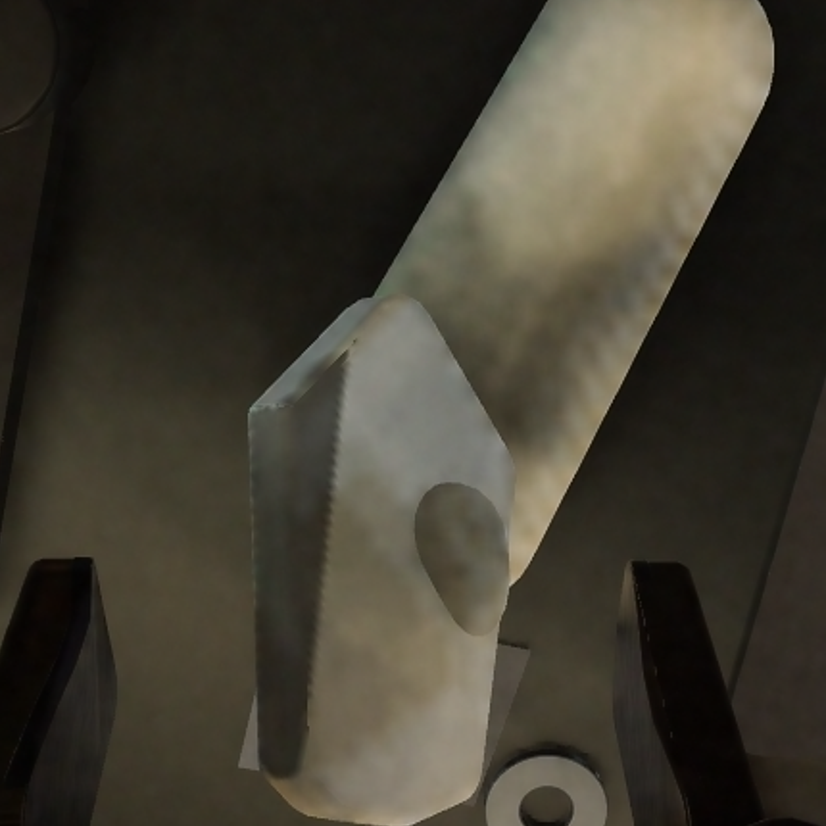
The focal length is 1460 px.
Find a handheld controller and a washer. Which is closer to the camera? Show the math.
Handheld controller: pixel (465, 481), depth ≈ 17.0 cm
Washer: pixel (513, 773), depth ≈ 22.9 cm
Comparison: 17.0 < 22.9
Closer: handheld controller
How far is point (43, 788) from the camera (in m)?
0.131
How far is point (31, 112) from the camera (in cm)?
18.8
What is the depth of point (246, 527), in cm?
22.4
